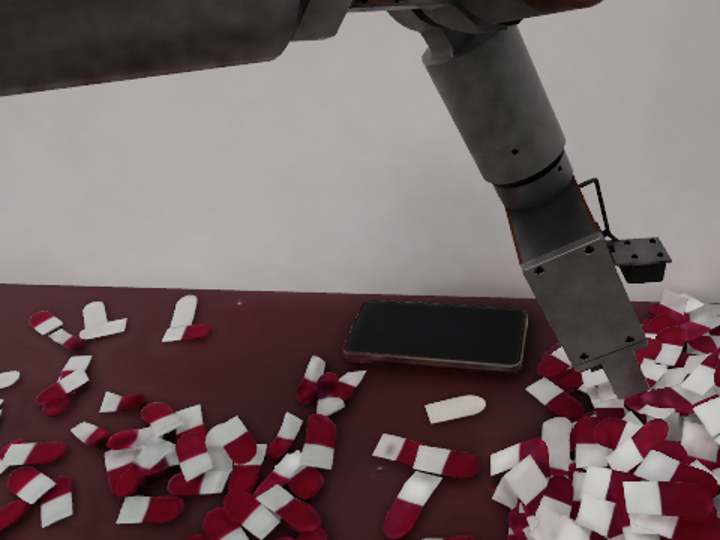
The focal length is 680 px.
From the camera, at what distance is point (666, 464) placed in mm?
440

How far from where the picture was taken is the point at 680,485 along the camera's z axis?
414 millimetres

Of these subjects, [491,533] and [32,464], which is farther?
[32,464]

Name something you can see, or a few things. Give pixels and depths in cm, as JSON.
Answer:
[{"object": "plain white tag", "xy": [461, 404], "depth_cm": 57.9}, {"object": "black phone", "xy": [432, 342], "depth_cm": 63.4}]

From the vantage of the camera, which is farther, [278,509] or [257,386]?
[257,386]

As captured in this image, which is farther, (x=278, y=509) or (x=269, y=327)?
(x=269, y=327)

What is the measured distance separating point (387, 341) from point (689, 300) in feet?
0.934

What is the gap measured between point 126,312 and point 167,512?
0.297 m

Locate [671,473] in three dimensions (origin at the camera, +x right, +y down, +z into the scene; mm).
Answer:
(204, 133, 433)

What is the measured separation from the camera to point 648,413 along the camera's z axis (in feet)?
1.610

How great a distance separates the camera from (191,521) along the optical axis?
21.25 inches

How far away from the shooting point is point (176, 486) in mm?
564

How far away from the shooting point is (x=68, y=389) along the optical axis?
0.677 meters

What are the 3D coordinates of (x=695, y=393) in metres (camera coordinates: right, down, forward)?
(0.244, 0.090, 0.481)

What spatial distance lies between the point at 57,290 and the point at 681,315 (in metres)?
0.699

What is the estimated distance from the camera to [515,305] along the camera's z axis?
26.60 inches

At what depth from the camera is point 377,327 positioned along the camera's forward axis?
665 millimetres

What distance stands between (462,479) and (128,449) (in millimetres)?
292
